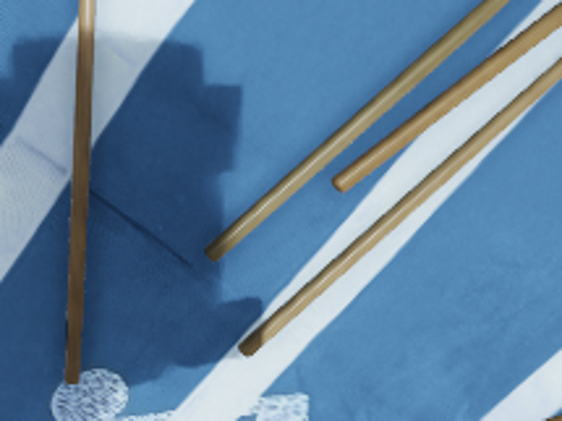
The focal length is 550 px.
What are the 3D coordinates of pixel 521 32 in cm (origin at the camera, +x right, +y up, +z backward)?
(7.9, 6.3, -25.7)

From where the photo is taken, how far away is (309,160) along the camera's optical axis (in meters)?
0.239

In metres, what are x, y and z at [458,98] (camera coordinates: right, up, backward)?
(0.059, 0.040, -0.252)

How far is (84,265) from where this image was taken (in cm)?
21.8

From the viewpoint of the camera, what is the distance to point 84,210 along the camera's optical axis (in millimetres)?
211

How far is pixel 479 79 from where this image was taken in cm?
25.3

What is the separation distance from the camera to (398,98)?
0.244 metres

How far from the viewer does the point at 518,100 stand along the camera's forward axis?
263 mm

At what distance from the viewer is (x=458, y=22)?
0.248 metres

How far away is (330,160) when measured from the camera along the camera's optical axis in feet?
0.794
